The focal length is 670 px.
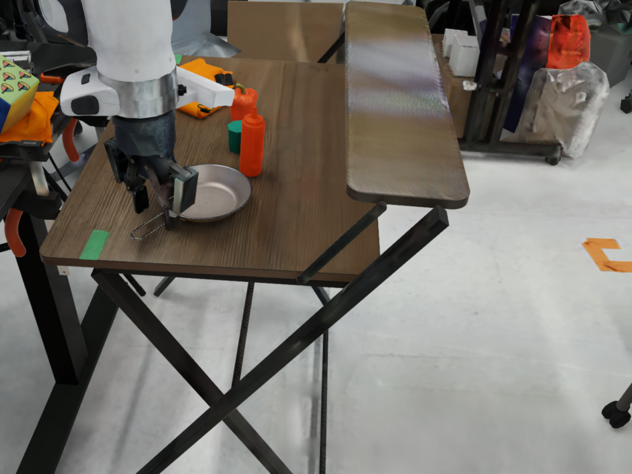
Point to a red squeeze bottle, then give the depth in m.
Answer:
(253,151), 0.999 m

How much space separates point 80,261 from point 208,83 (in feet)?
0.94

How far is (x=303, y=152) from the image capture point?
1.09 m

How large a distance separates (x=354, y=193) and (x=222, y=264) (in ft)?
0.68

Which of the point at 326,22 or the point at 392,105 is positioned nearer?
the point at 392,105

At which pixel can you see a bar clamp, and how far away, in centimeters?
[27,199], 103.6 centimeters

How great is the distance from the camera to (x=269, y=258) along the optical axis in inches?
34.79

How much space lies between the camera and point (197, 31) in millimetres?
1798

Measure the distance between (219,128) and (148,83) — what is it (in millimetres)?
406

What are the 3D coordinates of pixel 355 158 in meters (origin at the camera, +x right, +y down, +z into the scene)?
(0.049, -0.099, 0.840)

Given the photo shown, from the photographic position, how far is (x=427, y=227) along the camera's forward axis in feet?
2.55

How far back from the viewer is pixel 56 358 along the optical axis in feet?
4.75

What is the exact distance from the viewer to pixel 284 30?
97.50 inches

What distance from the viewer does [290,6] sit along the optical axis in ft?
7.95

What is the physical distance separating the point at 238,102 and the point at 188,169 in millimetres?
325

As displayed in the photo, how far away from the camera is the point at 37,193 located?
3.407ft

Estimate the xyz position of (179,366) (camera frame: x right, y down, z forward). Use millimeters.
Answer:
(-206, 195, 1005)

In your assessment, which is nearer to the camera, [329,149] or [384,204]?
[384,204]
